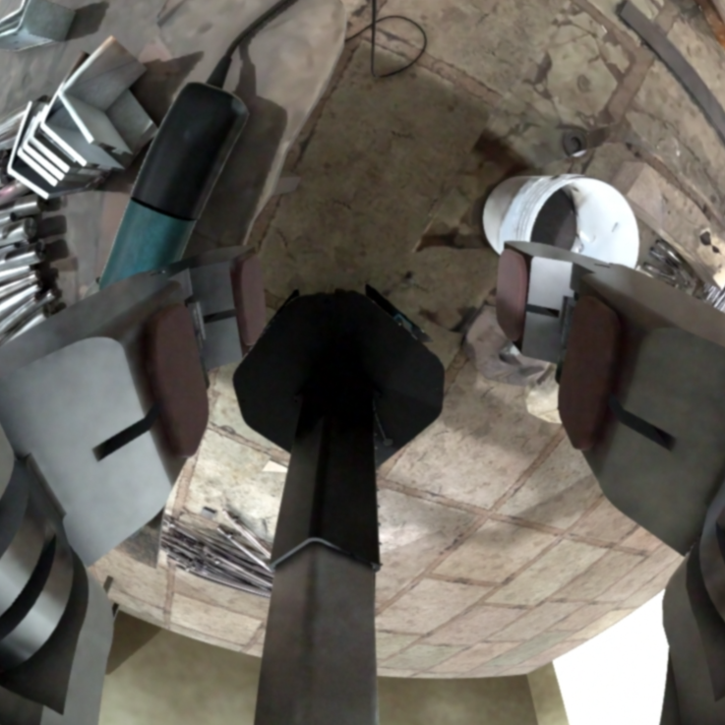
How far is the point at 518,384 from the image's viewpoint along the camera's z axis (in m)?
1.240

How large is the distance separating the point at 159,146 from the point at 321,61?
149mm

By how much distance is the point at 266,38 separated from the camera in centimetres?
23.4

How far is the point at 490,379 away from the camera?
1260 millimetres

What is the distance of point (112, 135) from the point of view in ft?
0.774

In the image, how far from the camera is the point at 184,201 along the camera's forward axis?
0.250 metres

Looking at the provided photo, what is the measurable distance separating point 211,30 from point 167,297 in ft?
1.105

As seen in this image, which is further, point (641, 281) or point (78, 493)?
point (641, 281)

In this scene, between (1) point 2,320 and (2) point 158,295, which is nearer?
(2) point 158,295

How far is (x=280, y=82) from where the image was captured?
256 millimetres

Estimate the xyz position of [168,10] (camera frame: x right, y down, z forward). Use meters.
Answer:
(-0.183, -0.327, 0.208)

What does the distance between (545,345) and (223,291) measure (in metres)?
0.102

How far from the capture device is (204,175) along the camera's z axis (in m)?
0.249

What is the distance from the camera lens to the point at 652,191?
0.829 metres

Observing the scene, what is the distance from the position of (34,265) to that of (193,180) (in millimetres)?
273

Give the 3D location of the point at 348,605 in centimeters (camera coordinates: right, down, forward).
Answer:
(-2.2, 34.1, 45.5)

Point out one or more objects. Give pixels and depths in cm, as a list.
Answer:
- steel angle bracket (94,81): 19.5 cm
- long flat metal bar (695,87): 70.3 cm

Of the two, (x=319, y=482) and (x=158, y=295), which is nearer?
(x=158, y=295)
